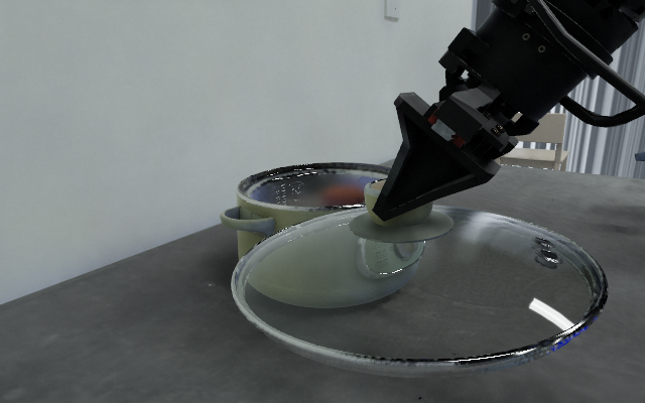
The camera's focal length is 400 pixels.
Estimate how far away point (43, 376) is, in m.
0.39
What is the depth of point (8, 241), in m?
0.53
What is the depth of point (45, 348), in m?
0.43
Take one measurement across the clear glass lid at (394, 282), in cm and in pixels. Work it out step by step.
Physical span: about 20.2 cm
Edge pixels: (259, 241), (574, 337)
Span in the image = sqrt((574 - 259)^2 + (337 - 241)^2) = 329 px
